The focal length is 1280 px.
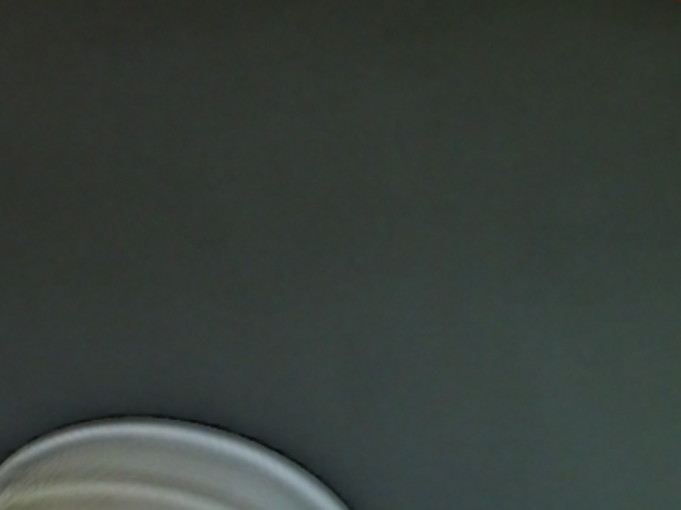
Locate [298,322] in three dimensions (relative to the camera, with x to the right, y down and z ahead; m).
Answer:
(-0.008, 0.013, 0.246)

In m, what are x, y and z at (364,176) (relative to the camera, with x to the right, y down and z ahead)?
(0.004, -0.014, 0.226)

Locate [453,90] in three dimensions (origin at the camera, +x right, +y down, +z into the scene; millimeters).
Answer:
(19, -28, 213)

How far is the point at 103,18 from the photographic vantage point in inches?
8.56

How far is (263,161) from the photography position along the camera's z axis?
22.8 centimetres

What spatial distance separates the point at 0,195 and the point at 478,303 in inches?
3.55

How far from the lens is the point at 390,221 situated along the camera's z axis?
0.230m

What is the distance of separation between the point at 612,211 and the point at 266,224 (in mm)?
63

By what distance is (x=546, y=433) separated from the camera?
252mm

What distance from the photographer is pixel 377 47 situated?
21.1 centimetres

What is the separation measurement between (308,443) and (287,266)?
1.72 inches

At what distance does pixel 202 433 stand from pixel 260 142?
6.8 centimetres

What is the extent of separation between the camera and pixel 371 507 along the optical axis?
0.271m

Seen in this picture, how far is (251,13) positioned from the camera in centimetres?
21.2

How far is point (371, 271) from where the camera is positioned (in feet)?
0.777

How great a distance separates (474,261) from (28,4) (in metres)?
0.089

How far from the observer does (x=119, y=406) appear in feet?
0.873
